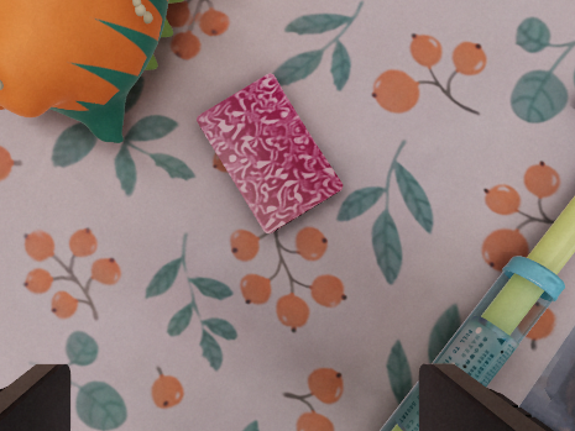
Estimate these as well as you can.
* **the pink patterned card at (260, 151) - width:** 57 mm
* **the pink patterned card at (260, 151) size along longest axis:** 86 mm
